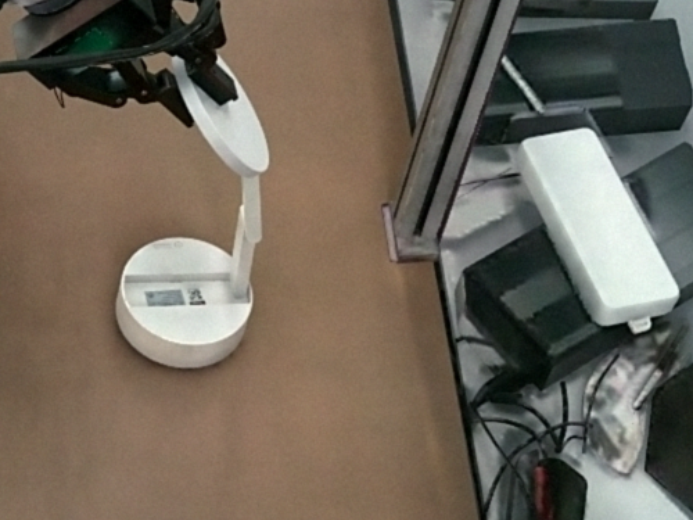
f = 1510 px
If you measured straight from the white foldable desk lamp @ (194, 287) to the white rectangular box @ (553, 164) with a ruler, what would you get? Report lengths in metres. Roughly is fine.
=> 0.4
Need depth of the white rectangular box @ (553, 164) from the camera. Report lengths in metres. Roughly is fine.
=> 1.5
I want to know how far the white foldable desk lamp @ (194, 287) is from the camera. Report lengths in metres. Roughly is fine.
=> 1.3
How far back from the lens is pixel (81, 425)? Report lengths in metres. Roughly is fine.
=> 1.2
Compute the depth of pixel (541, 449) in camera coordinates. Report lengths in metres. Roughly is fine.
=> 1.3
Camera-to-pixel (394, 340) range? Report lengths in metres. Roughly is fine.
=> 1.4
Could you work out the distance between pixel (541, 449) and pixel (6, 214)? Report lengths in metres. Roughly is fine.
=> 0.5
